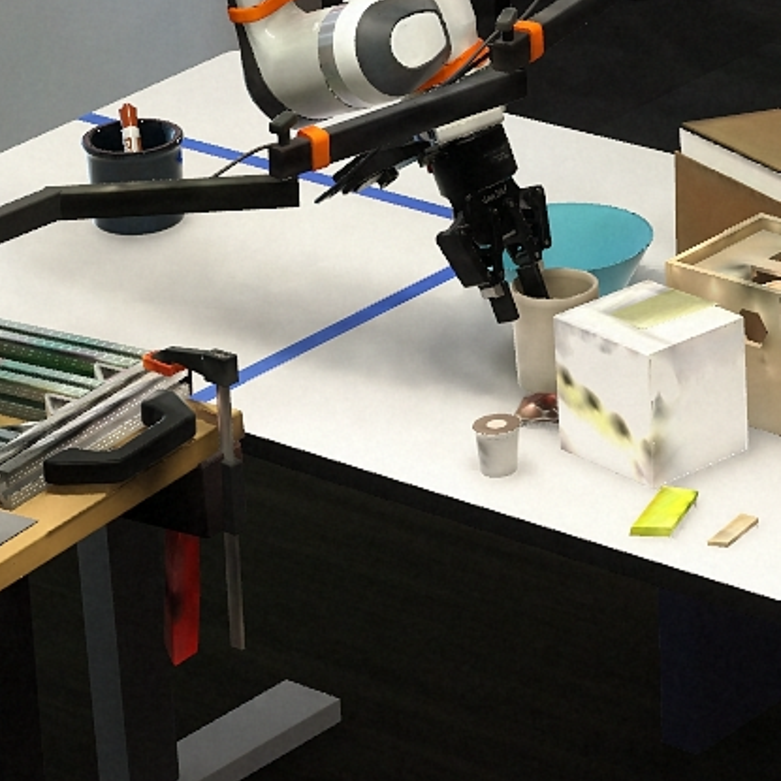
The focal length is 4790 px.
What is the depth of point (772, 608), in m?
4.01
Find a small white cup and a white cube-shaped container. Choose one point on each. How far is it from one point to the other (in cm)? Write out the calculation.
Small white cup: pixel (495, 454), depth ≈ 425.1 cm
White cube-shaped container: pixel (637, 358), depth ≈ 417.2 cm
Difference across the image ≈ 14.4 cm
Depth difference = 425.1 - 417.2 = 7.9 cm
Straight-line distance = √(difference across the image² + depth difference²) = √(14.4² + 7.9²) = 16.4 cm
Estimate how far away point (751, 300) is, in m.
4.26
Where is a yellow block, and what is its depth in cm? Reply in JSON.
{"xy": [678, 503], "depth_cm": 416.2}
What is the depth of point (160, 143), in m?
4.90
